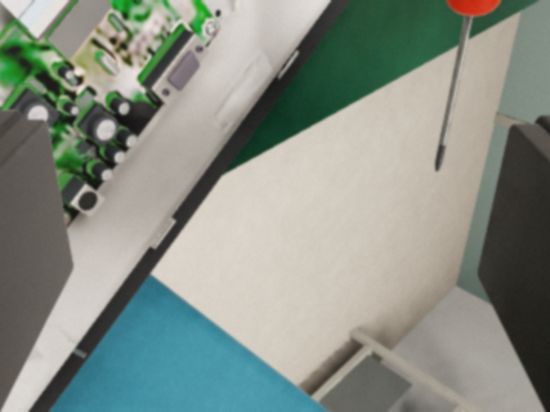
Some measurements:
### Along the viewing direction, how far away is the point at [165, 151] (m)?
0.274 m.

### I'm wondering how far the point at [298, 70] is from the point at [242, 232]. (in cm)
133.3 cm.

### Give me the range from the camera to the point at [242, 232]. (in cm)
165.1 cm.

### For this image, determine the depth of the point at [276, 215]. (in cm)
174.1 cm.

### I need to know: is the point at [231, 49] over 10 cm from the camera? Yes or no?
Yes.

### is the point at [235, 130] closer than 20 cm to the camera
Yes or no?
No.

